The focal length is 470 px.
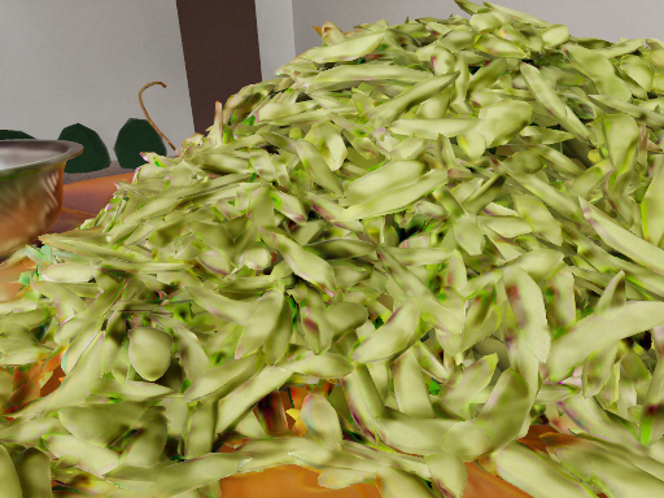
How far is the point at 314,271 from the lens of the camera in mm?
179

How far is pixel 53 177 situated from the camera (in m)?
0.399

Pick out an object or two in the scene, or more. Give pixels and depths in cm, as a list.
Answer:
- loose pod (152, 354): 17.4 cm

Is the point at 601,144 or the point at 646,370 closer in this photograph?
the point at 646,370

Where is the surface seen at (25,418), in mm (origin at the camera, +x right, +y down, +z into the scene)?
(-116, 64, 176)

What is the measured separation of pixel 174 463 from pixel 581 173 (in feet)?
0.684

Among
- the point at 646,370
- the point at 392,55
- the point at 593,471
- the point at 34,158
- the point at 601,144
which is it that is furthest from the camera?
the point at 34,158

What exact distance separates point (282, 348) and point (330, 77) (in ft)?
0.458

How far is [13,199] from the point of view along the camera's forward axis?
0.359 meters

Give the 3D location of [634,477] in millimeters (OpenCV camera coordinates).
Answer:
(91, 69, 140)

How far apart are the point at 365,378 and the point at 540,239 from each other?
0.331ft

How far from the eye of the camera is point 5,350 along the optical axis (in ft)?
0.750

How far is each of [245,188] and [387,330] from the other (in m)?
0.100

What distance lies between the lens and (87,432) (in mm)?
157

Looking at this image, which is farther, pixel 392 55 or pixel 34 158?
pixel 34 158

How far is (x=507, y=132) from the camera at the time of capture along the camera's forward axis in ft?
0.662

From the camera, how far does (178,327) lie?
0.623ft

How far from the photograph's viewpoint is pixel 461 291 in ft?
0.622
